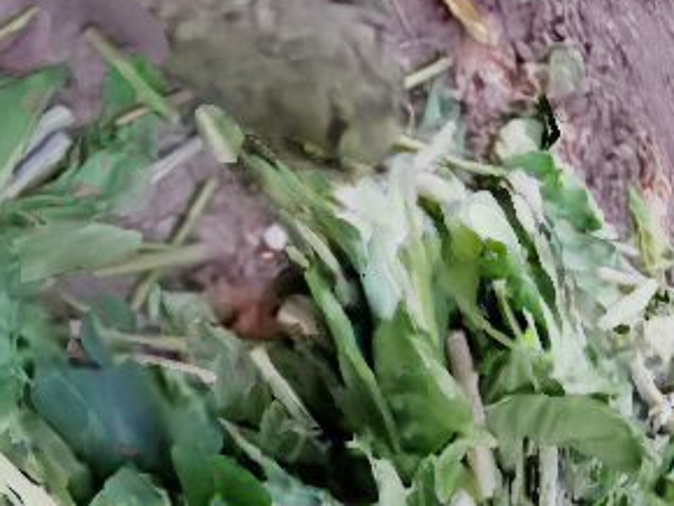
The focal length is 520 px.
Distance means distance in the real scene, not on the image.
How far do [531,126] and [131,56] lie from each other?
0.277m

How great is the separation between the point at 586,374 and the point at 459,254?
0.313 feet

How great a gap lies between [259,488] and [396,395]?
79 mm

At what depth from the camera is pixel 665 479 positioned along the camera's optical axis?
0.213m

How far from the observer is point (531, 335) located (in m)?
0.311

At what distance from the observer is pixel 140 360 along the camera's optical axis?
0.222m

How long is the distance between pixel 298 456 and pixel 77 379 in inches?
4.35

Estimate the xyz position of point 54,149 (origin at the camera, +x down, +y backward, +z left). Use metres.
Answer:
(-0.058, -0.251, 0.151)

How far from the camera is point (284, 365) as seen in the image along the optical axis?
260 mm

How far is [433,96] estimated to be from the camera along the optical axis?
1.135ft

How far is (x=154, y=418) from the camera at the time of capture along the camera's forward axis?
8.57 inches

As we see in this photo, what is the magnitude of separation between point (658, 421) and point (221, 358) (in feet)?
0.945

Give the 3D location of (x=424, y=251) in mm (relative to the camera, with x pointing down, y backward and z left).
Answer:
(-1, -275, -46)

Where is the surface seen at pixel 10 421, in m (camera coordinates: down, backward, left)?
(0.084, -0.208, 0.154)

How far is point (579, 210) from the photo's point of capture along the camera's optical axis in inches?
13.35

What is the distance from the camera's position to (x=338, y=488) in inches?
8.12

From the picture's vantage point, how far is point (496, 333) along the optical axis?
0.832 ft
